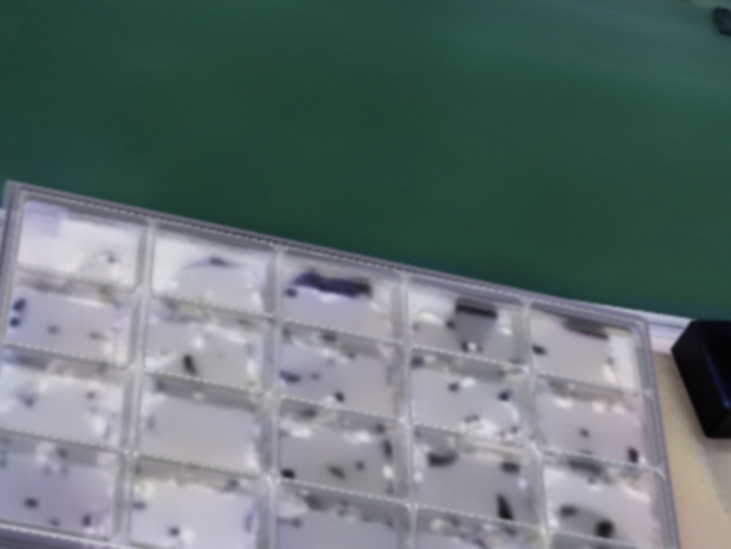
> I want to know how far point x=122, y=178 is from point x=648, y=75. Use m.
0.51m
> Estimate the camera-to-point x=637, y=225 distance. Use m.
1.44m
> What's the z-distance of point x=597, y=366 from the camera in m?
1.29m
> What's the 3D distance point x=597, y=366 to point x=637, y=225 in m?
0.19m
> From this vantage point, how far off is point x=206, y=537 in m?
1.08m
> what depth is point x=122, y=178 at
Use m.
1.30m
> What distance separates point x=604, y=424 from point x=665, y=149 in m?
0.34m
